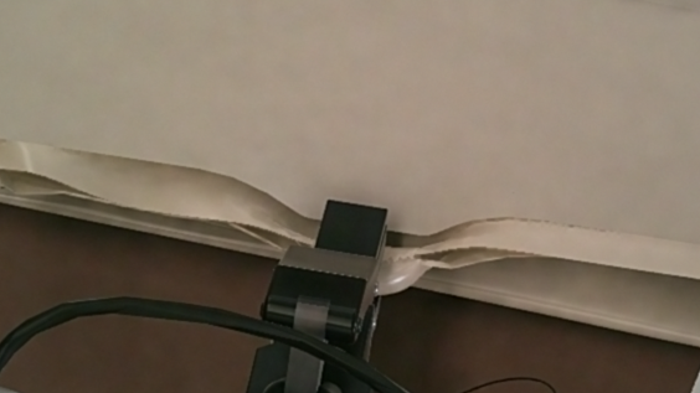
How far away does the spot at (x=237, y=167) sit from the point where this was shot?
4.8 feet
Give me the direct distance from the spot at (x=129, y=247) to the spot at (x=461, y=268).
0.4 feet
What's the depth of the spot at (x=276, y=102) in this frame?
4.8 feet
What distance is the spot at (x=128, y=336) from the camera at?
4.9 feet
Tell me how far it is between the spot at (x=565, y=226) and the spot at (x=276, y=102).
0.3 feet
